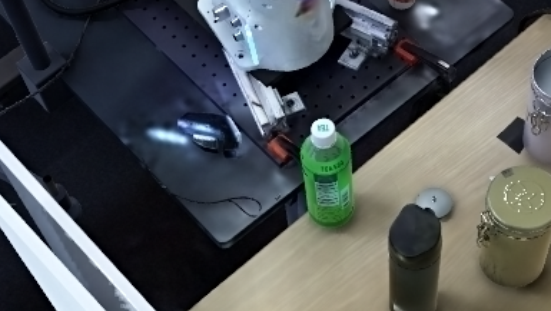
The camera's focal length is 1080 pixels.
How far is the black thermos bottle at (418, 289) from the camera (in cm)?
141.8
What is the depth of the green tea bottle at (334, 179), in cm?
141.8
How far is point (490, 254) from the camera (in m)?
1.42
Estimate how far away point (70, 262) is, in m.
1.11
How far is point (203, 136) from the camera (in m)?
1.63
